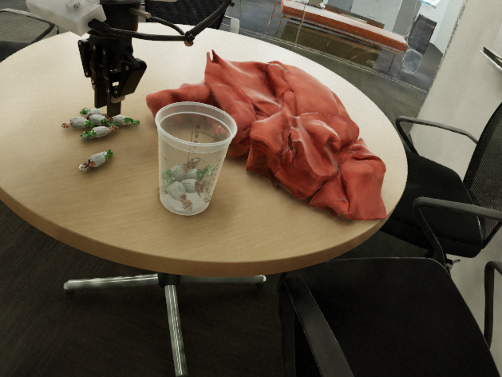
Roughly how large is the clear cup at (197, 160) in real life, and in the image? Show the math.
Actual size: about 13.4 cm
Edges: (194, 102), (201, 211)
Size in the image = sqrt((201 - 194)^2 + (211 - 102)^2) = 109 px
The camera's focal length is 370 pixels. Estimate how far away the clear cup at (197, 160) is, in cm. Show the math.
Distance from the camera = focal length * actual size / size in the image = 370 * 13.4 / 109 = 45.5 cm
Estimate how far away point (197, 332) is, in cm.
110.8
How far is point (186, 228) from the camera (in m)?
0.445
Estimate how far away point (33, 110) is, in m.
0.588
